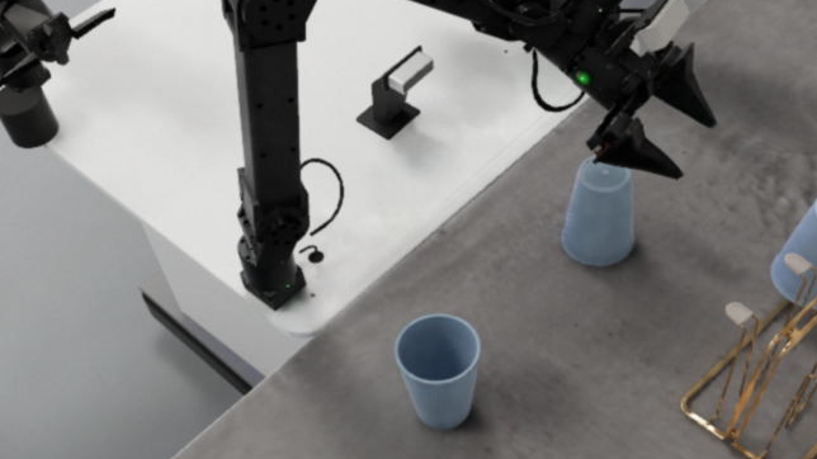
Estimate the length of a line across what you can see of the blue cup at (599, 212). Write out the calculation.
True span ≈ 7.3 cm
Endpoints: (569, 205), (632, 220)
Span in pixels = sqrt((632 - 569)^2 + (220 - 205)^2) = 65 px
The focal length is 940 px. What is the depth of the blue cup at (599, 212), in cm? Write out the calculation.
Depth = focal length * true span / span in pixels = 940 * 7.3 / 65 = 105.6 cm
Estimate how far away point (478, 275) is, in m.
1.102
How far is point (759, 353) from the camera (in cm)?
100.3
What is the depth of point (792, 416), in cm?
91.9
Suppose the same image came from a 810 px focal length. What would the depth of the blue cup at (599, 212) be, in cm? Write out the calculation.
Depth = focal length * true span / span in pixels = 810 * 7.3 / 65 = 91.0 cm
